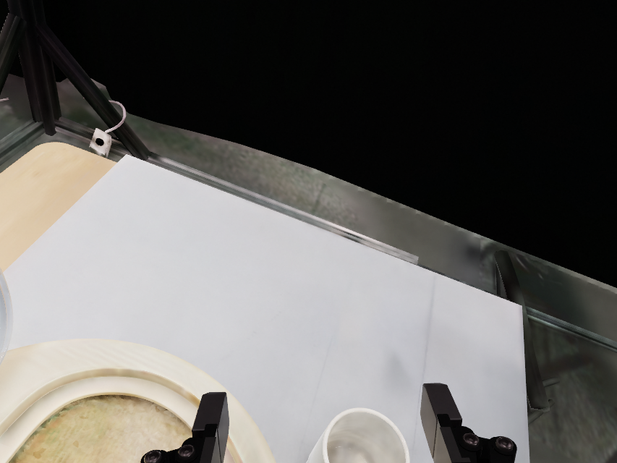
(1) Could you estimate how far the surface at 161,155 is from the camera?
Solution: Estimated at 159 centimeters.
(2) Could you estimate how far the surface at 557,445 is from the camera?
Solution: Estimated at 122 centimeters.
(3) Could you estimate how far the surface at 250,443 is from the camera?
Solution: Estimated at 24 centimeters.
(4) Could you estimate how far the surface at 328,166 is from the camera?
Solution: Estimated at 170 centimeters.
(5) Could you estimate how far the surface at 213,457 is from the camera?
Solution: Estimated at 15 centimeters.
